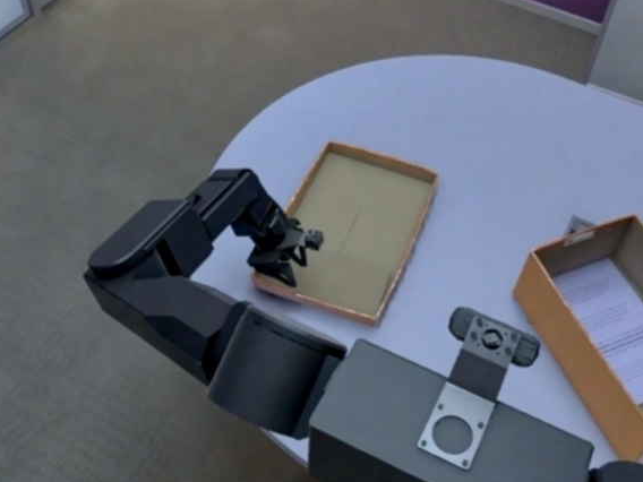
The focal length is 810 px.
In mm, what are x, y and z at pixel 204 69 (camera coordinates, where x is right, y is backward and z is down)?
(-439, -3080, -654)

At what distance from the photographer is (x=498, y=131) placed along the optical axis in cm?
187.9

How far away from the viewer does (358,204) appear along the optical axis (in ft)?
5.653

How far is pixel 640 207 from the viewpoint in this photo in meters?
1.745

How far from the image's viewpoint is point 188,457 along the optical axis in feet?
7.032

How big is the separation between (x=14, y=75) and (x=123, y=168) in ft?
2.108

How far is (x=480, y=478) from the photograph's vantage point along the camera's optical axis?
30.22 inches

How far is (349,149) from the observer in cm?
178.8

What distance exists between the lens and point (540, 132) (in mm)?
1882

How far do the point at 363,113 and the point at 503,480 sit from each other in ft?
4.113

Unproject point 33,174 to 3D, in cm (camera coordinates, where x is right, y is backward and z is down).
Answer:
(-93.0, -272.2, -22.3)

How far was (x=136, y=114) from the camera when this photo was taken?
2914 millimetres

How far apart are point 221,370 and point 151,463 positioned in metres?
1.366

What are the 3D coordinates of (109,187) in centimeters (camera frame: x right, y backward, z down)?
(-68.3, -269.9, -18.1)

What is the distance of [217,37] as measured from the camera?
320.2 cm
